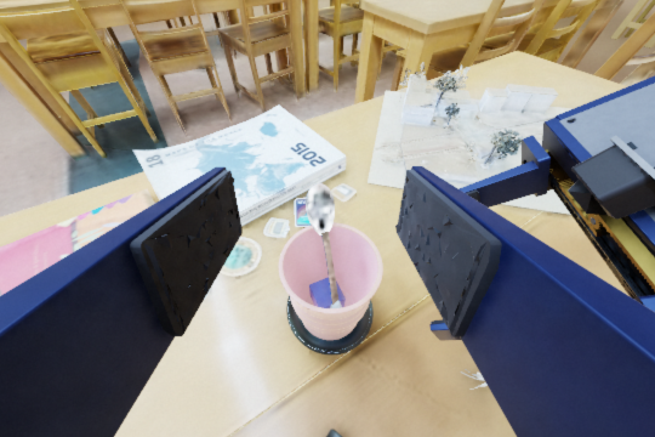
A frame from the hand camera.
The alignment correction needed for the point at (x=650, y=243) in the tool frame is 14.9 cm right and 2.2 cm down.
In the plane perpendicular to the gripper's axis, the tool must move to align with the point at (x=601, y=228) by 15.2 cm right and 2.7 cm down.
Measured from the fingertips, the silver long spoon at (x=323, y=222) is 11.5 cm away.
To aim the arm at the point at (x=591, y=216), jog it 15.0 cm right and 2.3 cm down.
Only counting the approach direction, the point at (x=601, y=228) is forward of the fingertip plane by 3.1 cm.
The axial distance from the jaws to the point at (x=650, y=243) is 0.8 cm.
